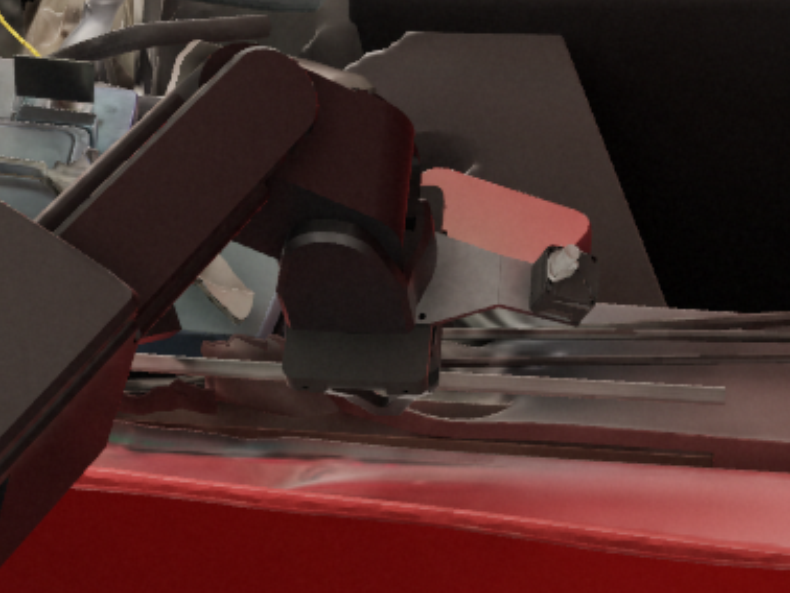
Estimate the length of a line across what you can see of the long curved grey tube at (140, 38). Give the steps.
True size ~ 15.5 cm
Endpoints: (56, 50), (269, 21)
Size in pixels = sqrt((269 - 56)**2 + (50 - 21)**2) = 215 px
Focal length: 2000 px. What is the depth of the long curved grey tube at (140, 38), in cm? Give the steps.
Distance from the camera = focal length * true size / size in pixels = 2000 * 15.5 / 215 = 144.2 cm
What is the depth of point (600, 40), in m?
1.53
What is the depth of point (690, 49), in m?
1.54
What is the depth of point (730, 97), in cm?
156.3
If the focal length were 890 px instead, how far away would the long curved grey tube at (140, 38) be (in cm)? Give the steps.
Distance from the camera = focal length * true size / size in pixels = 890 * 15.5 / 215 = 64.2 cm
